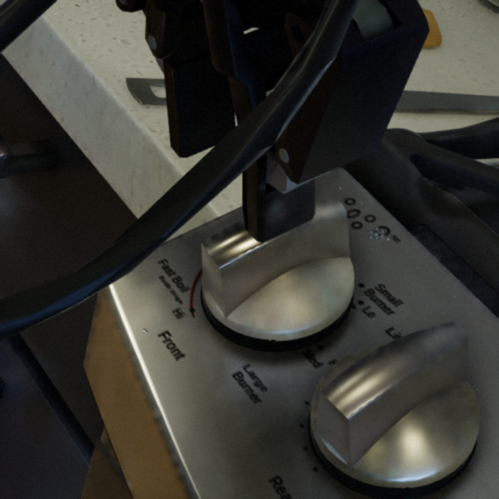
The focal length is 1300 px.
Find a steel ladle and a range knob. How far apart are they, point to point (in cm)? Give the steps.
Steel ladle: pixel (451, 100), depth: about 65.2 cm
Range knob: pixel (248, 277), depth: about 43.2 cm
Difference in the image plane: about 13.2 cm
Depth difference = 65.2 - 43.2 = 22.0 cm
Total distance = sqrt(difference in the image plane^2 + depth difference^2) = sqrt(13.2^2 + 22.0^2) = 25.7 cm
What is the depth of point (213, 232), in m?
0.481
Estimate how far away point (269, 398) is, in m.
0.427
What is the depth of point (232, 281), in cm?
43.0
